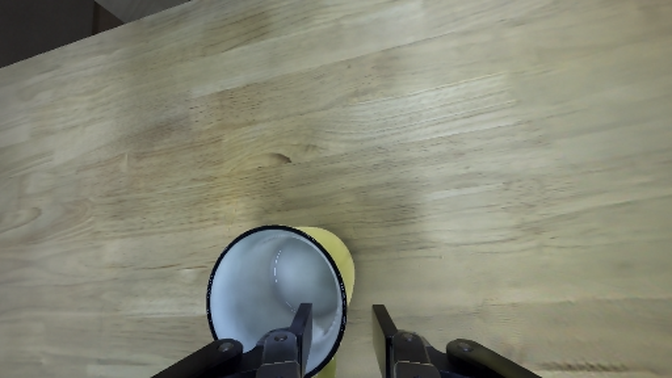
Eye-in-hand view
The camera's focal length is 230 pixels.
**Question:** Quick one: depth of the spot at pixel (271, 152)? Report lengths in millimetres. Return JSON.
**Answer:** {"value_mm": 250}

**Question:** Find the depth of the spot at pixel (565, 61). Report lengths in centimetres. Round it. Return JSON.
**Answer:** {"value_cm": 20}

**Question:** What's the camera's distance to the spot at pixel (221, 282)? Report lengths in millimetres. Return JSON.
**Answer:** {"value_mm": 157}

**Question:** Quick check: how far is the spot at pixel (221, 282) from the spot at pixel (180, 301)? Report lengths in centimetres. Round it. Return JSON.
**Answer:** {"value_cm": 15}

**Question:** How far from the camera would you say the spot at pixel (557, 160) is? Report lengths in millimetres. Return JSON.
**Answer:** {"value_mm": 192}

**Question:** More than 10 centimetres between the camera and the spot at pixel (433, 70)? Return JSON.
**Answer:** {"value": true}

